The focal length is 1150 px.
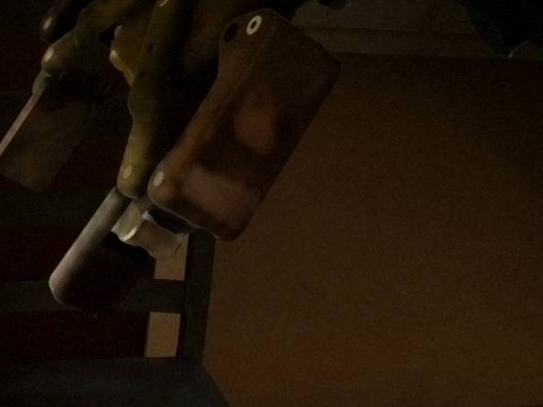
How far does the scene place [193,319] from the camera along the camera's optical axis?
160.1 centimetres

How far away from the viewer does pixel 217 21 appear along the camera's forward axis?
0.325 metres

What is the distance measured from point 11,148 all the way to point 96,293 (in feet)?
0.305

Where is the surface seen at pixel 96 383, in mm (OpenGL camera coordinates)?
(-236, -243, -1537)

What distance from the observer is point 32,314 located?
6.644 ft

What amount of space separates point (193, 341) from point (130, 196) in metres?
1.309

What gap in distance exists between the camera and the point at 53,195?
1509mm

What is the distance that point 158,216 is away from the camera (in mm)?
316

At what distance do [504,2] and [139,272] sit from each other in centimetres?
13.9

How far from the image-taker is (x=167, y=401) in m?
1.522

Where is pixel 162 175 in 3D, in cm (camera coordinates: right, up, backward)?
(-2.9, 0.7, -30.3)

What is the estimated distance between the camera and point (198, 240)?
1.562 meters

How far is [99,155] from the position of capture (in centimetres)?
193.4

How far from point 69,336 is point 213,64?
1.788m

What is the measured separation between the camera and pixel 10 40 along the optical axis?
1.800 metres

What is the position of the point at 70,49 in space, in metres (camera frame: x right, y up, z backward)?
(-0.068, 0.052, -0.390)
